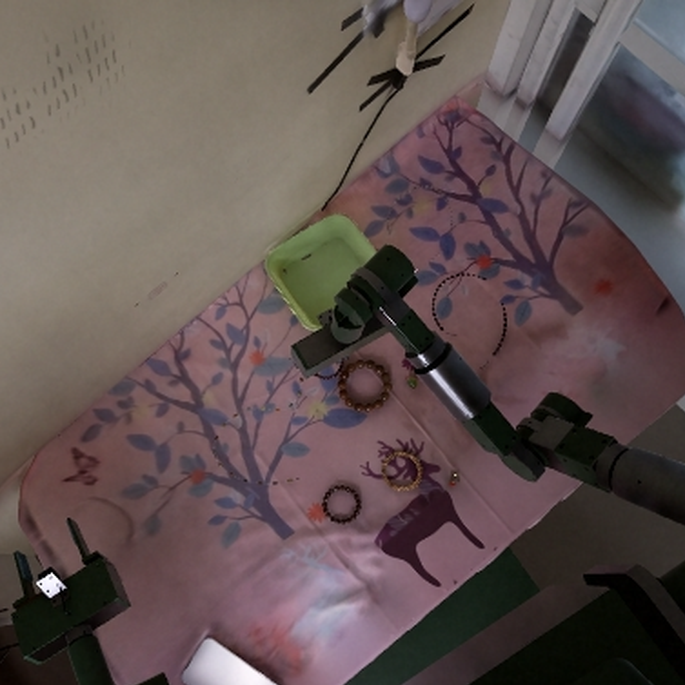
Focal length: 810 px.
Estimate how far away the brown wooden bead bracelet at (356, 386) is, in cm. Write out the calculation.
Actual size ≈ 9.0 cm
Edges: (337, 386), (392, 386)
Apparent size = 392 - 337 = 55 px
Distance from the camera = focal length · actual size / apparent size = 810 · 9.0 / 55 = 132.5 cm
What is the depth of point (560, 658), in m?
0.66
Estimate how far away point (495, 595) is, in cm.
150.8
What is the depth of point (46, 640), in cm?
111.1
